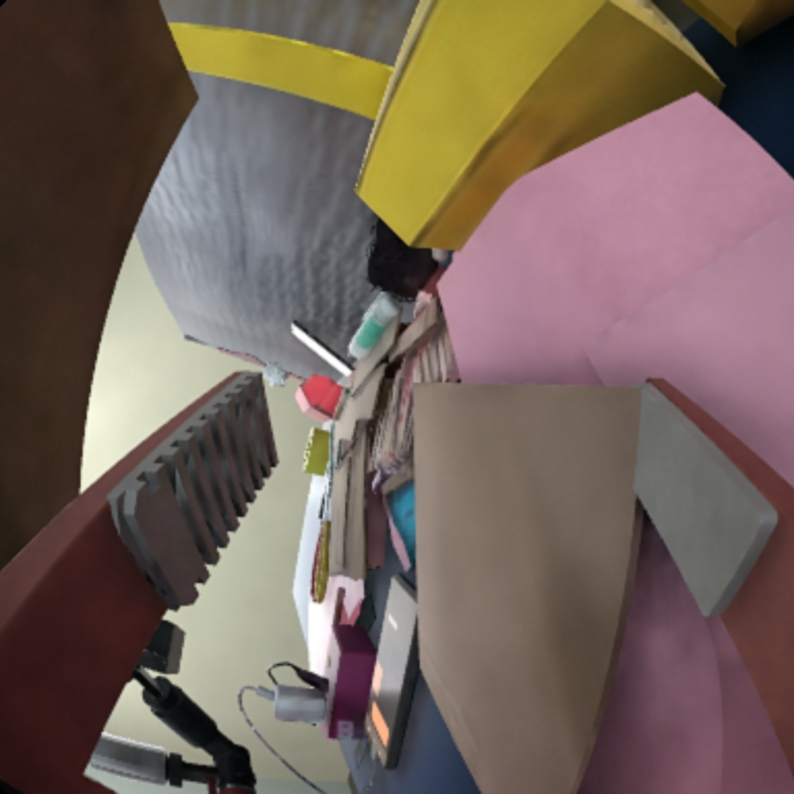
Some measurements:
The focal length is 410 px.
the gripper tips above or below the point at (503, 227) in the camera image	Below
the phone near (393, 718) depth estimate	23 centimeters
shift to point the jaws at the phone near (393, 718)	Left by 4 centimeters, down by 28 centimeters
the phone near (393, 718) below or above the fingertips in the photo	Below
